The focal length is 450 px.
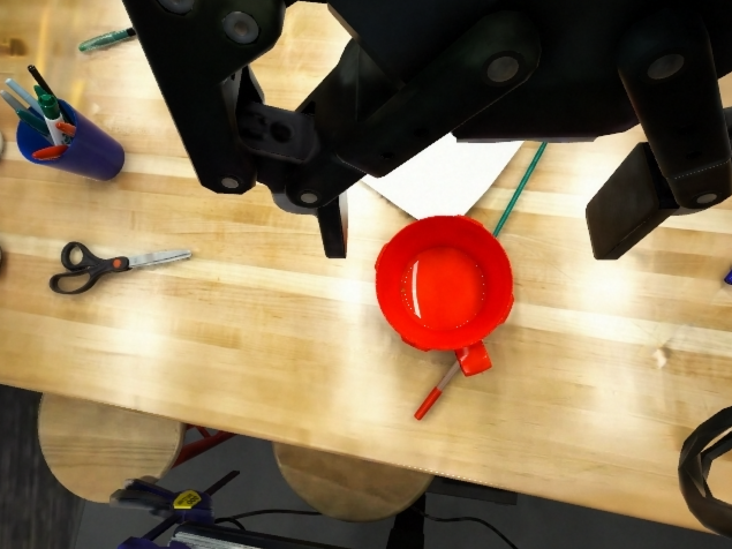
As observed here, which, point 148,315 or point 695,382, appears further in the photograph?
point 148,315

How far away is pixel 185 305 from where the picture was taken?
58.1cm

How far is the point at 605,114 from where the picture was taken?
0.296ft

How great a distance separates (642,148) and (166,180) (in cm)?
59.7

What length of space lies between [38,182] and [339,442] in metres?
0.55

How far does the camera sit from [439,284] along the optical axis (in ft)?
1.73

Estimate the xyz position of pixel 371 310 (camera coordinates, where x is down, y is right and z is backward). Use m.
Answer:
(0.044, 0.007, -0.541)

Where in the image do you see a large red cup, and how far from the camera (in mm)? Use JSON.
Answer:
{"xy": [451, 265], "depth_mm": 526}

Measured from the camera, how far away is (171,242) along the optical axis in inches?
23.40

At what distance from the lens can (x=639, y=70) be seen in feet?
0.23

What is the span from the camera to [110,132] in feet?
2.06

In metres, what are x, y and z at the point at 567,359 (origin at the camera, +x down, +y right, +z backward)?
(0.094, 0.223, -0.500)

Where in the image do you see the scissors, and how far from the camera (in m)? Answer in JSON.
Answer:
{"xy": [122, 262], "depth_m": 0.586}

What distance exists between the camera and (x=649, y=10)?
0.224 feet

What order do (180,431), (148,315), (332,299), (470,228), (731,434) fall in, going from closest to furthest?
(731,434) < (470,228) < (332,299) < (148,315) < (180,431)

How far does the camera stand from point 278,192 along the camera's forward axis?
122 mm

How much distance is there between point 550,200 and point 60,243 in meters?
0.64

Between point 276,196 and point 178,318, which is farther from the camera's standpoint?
point 178,318

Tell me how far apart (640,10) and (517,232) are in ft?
1.56
